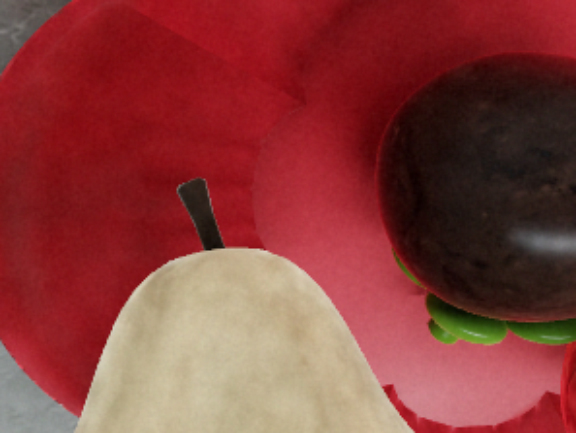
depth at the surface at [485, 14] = 170 mm
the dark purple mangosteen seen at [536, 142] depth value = 118 mm
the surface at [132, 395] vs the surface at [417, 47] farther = the surface at [417, 47]
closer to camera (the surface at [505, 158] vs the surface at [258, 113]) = the surface at [505, 158]
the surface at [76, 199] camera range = 134 mm
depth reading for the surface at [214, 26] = 139 mm
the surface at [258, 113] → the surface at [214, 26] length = 29 mm
